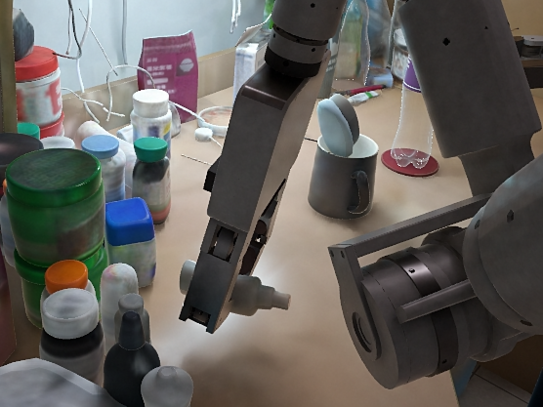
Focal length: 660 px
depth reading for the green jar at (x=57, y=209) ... 63 cm.
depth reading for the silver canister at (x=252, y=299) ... 67 cm.
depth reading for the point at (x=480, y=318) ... 44 cm.
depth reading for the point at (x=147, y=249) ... 76 cm.
